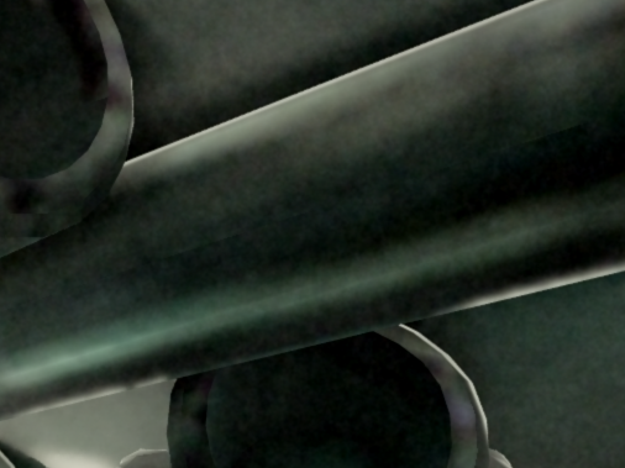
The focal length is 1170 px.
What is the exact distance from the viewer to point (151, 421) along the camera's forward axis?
119 millimetres

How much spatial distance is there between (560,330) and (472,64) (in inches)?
1.53

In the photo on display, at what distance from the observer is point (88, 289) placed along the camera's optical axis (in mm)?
74

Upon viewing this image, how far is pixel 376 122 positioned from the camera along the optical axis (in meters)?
0.062

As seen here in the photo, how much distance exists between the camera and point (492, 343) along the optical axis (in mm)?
97

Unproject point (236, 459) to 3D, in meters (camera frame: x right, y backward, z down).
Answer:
(-0.007, -0.104, 0.020)

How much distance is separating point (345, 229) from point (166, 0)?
2.1cm

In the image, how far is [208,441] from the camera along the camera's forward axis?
86 millimetres

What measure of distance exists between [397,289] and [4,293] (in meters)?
0.029

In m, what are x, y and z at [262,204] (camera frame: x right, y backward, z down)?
(-0.003, -0.066, -0.002)

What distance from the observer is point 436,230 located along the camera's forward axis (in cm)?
6.1

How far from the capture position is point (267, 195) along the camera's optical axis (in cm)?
6.6

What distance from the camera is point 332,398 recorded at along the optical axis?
0.335 ft

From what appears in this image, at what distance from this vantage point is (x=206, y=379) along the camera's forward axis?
0.089 meters

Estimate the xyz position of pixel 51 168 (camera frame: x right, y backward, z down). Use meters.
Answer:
(-0.016, -0.069, -0.004)
